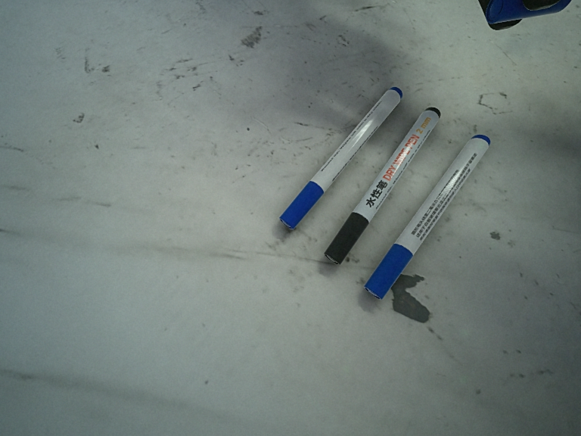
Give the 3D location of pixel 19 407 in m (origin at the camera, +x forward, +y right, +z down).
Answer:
(0.149, -0.171, 0.119)

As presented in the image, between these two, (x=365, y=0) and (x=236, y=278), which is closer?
(x=236, y=278)

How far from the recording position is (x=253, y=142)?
19.1cm

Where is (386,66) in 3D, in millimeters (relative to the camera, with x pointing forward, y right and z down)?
(203, 82, -130)

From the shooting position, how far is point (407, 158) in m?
0.164

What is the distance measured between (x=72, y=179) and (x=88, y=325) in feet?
0.385

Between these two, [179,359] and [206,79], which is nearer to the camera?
[179,359]

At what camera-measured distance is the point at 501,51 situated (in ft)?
0.653

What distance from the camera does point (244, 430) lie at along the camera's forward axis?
0.138 meters

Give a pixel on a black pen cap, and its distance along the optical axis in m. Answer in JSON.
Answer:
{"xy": [350, 227], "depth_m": 0.152}

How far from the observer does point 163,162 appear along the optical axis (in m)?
0.192

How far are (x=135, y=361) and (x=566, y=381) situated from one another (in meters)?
0.256

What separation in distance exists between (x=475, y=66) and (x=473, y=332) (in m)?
0.207

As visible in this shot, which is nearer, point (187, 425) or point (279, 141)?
point (187, 425)

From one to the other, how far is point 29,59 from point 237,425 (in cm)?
37.4

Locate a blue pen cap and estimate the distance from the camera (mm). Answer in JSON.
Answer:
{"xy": [293, 213], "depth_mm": 158}

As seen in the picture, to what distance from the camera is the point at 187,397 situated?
0.474 ft

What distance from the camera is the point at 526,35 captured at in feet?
0.663

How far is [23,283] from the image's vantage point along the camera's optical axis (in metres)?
0.172

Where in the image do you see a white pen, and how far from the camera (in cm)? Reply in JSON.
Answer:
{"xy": [391, 174], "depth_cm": 16.1}
